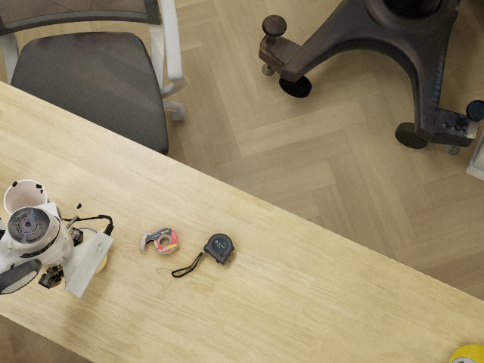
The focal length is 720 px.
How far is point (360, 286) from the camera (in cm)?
168.6
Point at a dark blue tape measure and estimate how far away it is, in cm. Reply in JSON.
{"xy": [221, 246], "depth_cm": 167.7}
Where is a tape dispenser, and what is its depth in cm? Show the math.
Pixel: (167, 231)
Edges: (141, 241), (179, 241)
Apparent size = 179 − 141 = 38 px
Real size ≈ 8.8 cm
Depth = focal length × real size ÷ apparent size = 720 × 8.8 ÷ 38 = 166.7 cm
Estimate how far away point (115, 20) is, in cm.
216.2
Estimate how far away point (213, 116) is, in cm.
259.3
